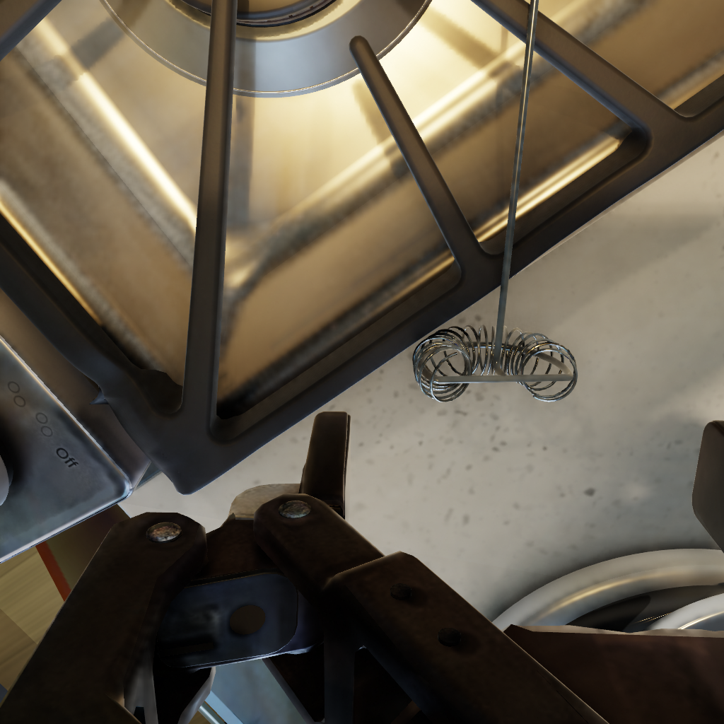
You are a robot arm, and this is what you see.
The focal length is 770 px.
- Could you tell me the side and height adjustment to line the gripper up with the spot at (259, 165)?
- 7.6cm to the left; 4.4cm up.
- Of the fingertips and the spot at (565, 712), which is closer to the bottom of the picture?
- The spot at (565, 712).
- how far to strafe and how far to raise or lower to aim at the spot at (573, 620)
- 5.1cm to the right; 13.2cm down.
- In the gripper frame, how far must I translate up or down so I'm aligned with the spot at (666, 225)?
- 2.5cm up.
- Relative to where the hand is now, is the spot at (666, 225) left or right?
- Right.
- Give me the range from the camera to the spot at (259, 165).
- 30.3cm.
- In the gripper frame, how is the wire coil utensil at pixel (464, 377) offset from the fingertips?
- 0.3cm to the left; 1.1cm down; 6.8cm forward.
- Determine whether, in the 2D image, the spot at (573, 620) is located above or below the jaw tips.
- Below.
